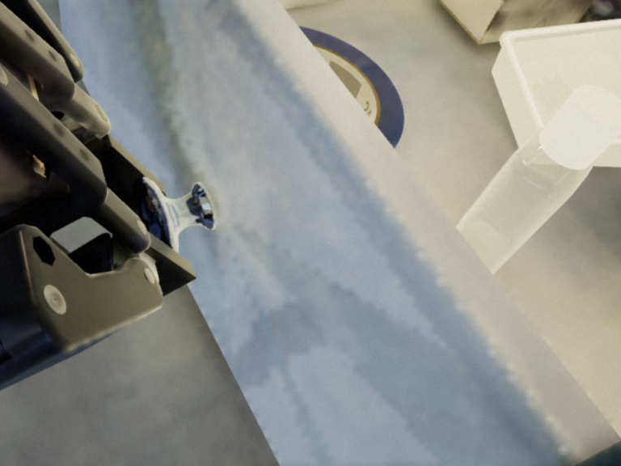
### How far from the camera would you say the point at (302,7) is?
37.5 cm

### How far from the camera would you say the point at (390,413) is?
14.2 cm

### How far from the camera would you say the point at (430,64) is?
37.5 cm

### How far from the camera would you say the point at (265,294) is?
18.7 cm

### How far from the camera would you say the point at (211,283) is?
23.2 cm

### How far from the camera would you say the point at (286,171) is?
15.0 cm

